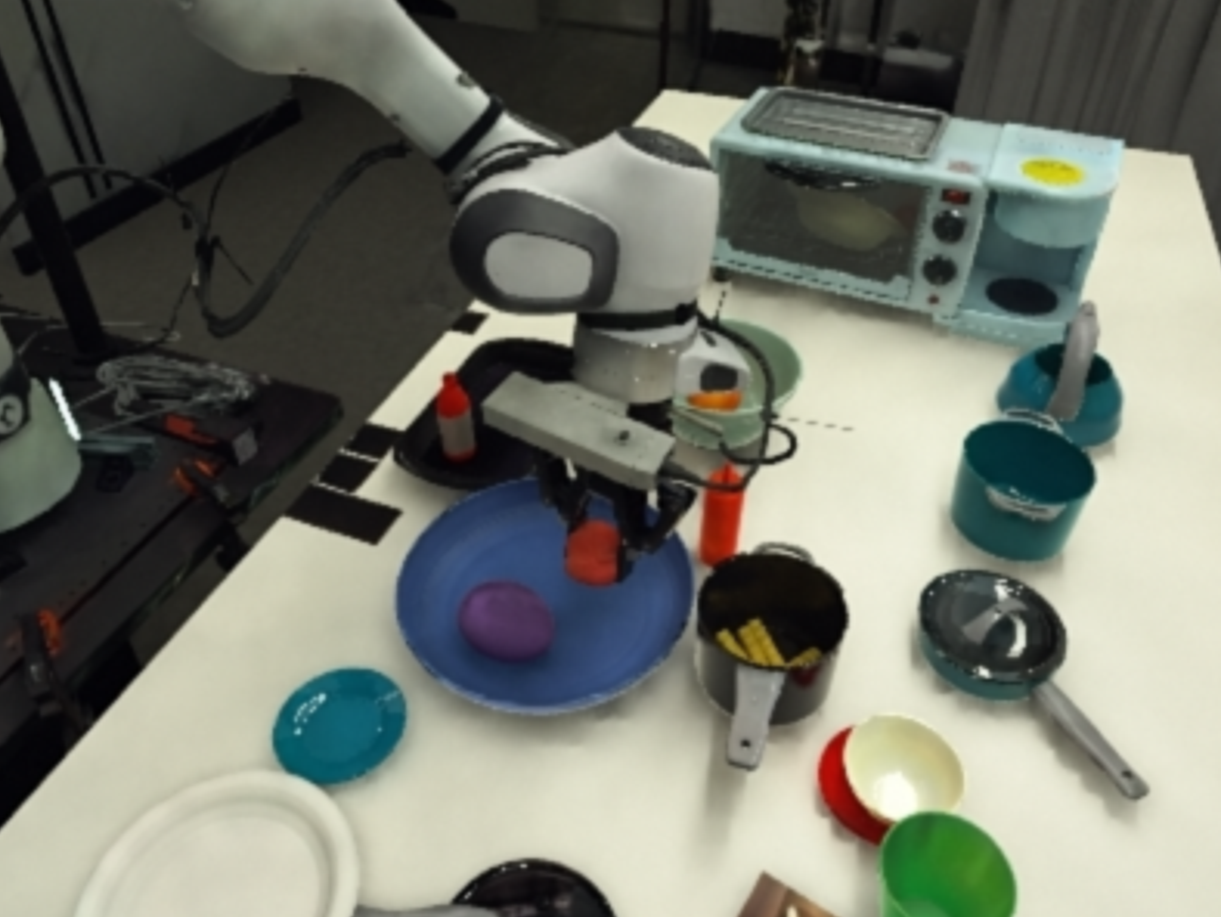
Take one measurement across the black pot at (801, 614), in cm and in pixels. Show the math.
Physical size ≈ 10.6 cm
Opposite edges: (697, 656), (839, 656)
Size in pixels = 839 - 697 = 142 px
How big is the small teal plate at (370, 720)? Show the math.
Physical size ≈ 9.9 cm
Opposite edges: (273, 726), (405, 726)
Size in pixels = 405 - 273 = 132 px
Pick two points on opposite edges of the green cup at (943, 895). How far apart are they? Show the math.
Physical size ≈ 8.3 cm
Opposite edges: (880, 895), (1016, 895)
Size in pixels = 1016 - 880 = 136 px
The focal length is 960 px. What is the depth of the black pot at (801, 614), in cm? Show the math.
Distance from the camera = focal length · physical size / size in pixels = 960 · 10.6 / 142 = 71.7 cm
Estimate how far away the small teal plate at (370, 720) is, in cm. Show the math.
Distance from the camera = focal length · physical size / size in pixels = 960 · 9.9 / 132 = 72.0 cm
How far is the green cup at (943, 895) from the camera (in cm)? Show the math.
Distance from the camera = focal length · physical size / size in pixels = 960 · 8.3 / 136 = 58.6 cm
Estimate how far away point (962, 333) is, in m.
1.152
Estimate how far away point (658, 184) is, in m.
0.607
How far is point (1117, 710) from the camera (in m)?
0.743
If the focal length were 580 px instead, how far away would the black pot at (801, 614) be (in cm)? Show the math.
Distance from the camera = focal length · physical size / size in pixels = 580 · 10.6 / 142 = 43.3 cm
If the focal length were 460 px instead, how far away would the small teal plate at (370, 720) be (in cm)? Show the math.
Distance from the camera = focal length · physical size / size in pixels = 460 · 9.9 / 132 = 34.5 cm
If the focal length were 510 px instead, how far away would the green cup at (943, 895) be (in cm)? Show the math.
Distance from the camera = focal length · physical size / size in pixels = 510 · 8.3 / 136 = 31.1 cm
